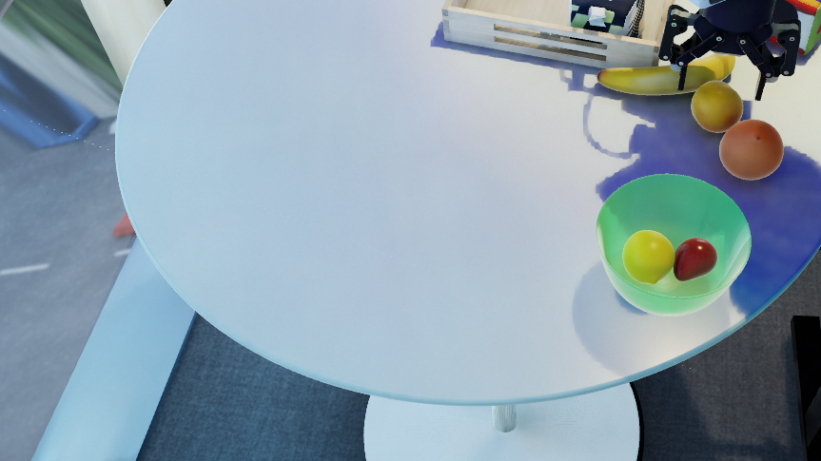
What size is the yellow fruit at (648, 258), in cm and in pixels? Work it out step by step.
Real size: about 5.5 cm
Edges: (648, 230), (648, 283)
Size in the image = 283 - 230 = 53 px
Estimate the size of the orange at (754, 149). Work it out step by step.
Real size: about 6.9 cm
Edges: (719, 149), (783, 149)
Size in the image = 783 - 719 = 64 px
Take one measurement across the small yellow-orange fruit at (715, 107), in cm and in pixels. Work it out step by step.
Real size: about 5.7 cm
Edges: (699, 124), (734, 89)
Size in the image = sqrt((734 - 699)^2 + (124 - 89)^2) = 49 px
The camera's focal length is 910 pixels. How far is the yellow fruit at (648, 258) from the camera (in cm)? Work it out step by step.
Depth = focal length * real size / size in the image = 910 * 5.5 / 53 = 94.4 cm
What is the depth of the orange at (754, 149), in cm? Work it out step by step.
Depth = focal length * real size / size in the image = 910 * 6.9 / 64 = 98.1 cm
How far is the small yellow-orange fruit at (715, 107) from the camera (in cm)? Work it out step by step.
Depth = focal length * real size / size in the image = 910 * 5.7 / 49 = 105.9 cm
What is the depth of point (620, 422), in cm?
198.6
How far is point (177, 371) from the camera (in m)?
2.08
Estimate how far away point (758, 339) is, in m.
2.13
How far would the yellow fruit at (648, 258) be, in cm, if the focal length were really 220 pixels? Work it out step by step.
Depth = focal length * real size / size in the image = 220 * 5.5 / 53 = 22.8 cm
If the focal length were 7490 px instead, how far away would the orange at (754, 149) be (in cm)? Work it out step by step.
Depth = focal length * real size / size in the image = 7490 * 6.9 / 64 = 807.5 cm
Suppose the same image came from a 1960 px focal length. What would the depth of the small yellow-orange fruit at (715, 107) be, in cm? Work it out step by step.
Depth = focal length * real size / size in the image = 1960 * 5.7 / 49 = 228.0 cm
